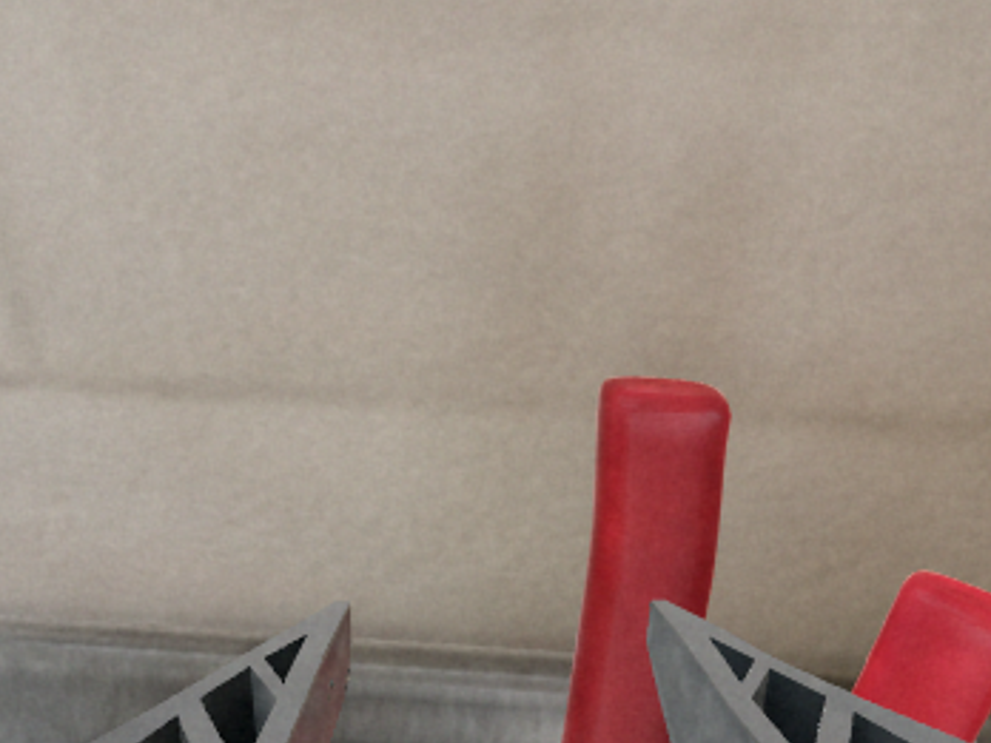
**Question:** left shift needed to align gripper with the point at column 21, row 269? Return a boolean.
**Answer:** True

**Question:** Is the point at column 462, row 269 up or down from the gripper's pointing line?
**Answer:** Down.

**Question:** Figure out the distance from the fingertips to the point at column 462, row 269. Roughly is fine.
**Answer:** 16 cm.

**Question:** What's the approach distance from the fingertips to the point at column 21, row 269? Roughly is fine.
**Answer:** 16 cm.

